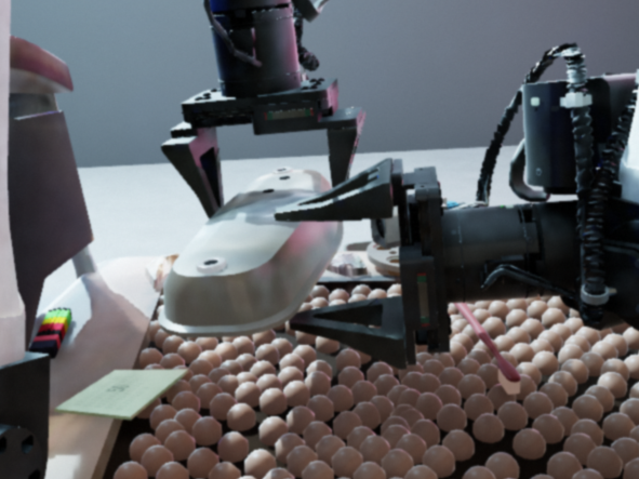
Comparing the multicoloured striped block seen at [53, 334] and the surface at [593, 174], the more distant object is the multicoloured striped block seen at [53, 334].
The depth of the pale green paper seen at [135, 387] is 52.2 cm.
The straight-line distance between the multicoloured striped block seen at [53, 334] and the pale green paper seen at [135, 387] is 11.5 cm.
The metal cover seen at [252, 278] and the red toothbrush seen at [509, 382] differ in depth, and the closer of them is the metal cover.
The surface at [538, 116] has a depth from the camera of 40.7 cm.
